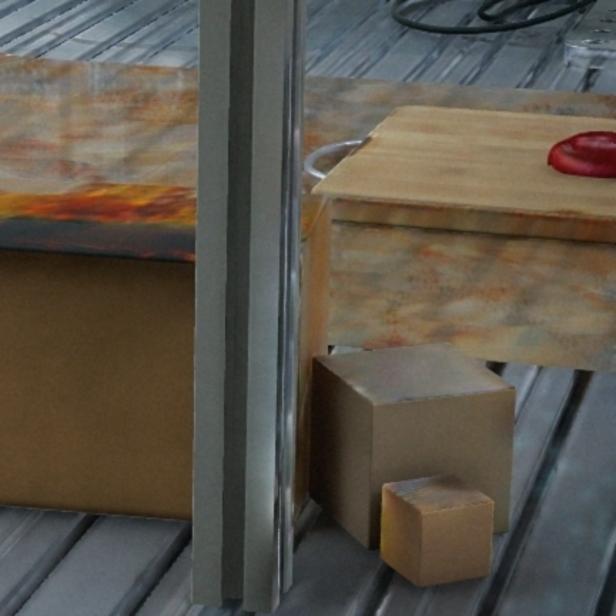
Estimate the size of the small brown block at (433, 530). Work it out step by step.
True size ≈ 4.1 cm
Opposite edges: (381, 530), (491, 530)
Size in pixels = 491 - 381 = 110 px
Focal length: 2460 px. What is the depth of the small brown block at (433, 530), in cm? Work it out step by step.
Depth = focal length × true size / size in pixels = 2460 × 4.1 / 110 = 91.7 cm
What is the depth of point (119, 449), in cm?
93.7
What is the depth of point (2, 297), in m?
0.930
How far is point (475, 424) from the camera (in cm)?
91.2
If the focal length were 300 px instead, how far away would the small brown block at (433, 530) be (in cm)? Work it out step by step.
Depth = focal length × true size / size in pixels = 300 × 4.1 / 110 = 11.2 cm
